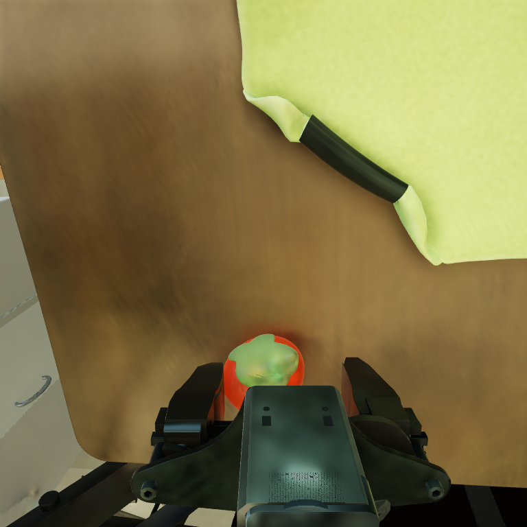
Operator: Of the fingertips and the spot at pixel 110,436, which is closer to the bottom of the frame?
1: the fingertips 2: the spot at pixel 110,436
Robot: 2: the spot at pixel 110,436
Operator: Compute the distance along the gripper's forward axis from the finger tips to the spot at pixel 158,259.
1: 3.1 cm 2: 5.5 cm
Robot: 1: 3.1 cm
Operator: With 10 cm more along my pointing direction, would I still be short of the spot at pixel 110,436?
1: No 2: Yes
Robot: 1: No
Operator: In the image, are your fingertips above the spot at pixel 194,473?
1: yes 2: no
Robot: 1: yes
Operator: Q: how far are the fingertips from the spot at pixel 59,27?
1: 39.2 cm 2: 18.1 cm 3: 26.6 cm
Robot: 2: 18.1 cm
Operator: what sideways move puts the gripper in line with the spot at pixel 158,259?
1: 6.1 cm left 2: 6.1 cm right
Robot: 1: 6.1 cm left
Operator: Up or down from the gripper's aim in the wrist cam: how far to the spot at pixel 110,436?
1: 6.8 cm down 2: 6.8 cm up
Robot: 1: 6.8 cm down
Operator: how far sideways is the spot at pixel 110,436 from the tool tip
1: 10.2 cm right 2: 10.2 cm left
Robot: 2: 10.2 cm left
